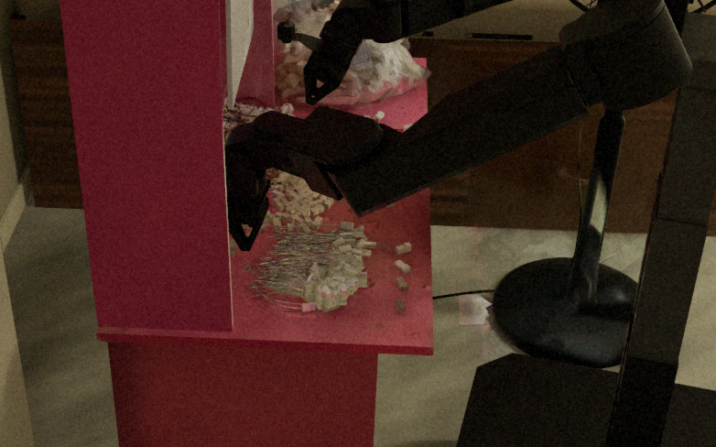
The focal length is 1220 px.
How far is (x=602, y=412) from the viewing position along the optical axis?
2.346 meters

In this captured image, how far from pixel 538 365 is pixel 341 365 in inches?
28.66

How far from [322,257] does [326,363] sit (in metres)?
0.168

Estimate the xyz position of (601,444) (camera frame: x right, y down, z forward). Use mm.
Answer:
(449, 408, 2276)

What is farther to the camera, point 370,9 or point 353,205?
point 370,9

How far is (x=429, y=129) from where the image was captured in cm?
154.1

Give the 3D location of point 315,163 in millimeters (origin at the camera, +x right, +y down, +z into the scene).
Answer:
(-57, -80, 1627)

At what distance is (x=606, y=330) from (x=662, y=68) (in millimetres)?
1460

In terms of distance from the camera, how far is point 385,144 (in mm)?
1569

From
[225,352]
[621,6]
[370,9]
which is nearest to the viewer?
[621,6]

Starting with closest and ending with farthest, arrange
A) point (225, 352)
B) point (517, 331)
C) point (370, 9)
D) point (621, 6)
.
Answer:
1. point (621, 6)
2. point (225, 352)
3. point (370, 9)
4. point (517, 331)

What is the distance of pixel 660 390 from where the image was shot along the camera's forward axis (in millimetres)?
1965

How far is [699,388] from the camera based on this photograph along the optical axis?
7.904 ft

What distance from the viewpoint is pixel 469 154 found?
1.551 metres

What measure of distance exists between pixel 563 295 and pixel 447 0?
3.547ft

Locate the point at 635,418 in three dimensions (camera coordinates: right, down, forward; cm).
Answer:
(45.3, 31.7, 200.9)

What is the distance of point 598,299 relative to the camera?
2927 mm

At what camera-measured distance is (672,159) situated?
173.8 centimetres

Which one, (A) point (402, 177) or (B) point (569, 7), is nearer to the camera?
(A) point (402, 177)

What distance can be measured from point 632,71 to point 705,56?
0.225 m

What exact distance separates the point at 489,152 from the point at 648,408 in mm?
661

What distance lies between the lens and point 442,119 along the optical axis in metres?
1.544

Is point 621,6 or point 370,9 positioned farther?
point 370,9
